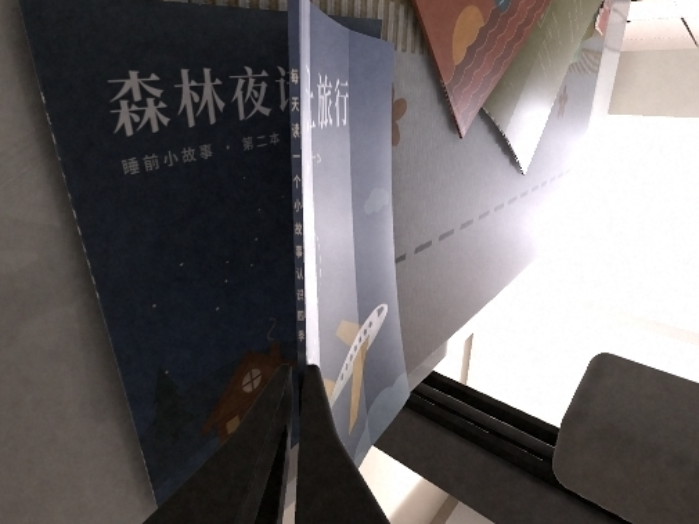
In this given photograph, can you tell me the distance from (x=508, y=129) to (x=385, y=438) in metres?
0.48

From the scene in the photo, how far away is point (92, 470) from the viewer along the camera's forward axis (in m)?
0.17

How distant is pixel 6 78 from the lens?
0.381 ft

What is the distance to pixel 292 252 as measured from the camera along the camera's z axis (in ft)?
0.71

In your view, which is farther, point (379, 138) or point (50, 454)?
point (379, 138)

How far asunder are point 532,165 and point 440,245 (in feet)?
0.75

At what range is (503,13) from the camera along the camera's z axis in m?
0.32

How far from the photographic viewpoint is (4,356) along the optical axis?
0.14 m

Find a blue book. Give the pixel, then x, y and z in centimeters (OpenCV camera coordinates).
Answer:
[337, 55], at (-0.5, -8.7, 17.4)

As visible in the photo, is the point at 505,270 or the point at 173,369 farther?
the point at 505,270

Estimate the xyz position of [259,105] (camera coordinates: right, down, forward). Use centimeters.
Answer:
(-3.9, -6.7, 17.8)

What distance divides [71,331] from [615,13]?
2.771ft

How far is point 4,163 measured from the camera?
0.400 ft

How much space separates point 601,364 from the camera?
516 millimetres

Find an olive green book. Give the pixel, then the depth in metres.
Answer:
[555, 39], 0.408 metres

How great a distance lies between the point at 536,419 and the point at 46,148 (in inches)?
24.63

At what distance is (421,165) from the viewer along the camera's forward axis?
1.010 ft

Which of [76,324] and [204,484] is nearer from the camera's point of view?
[204,484]

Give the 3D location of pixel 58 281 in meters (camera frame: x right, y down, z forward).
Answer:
(-0.098, 0.006, 0.143)
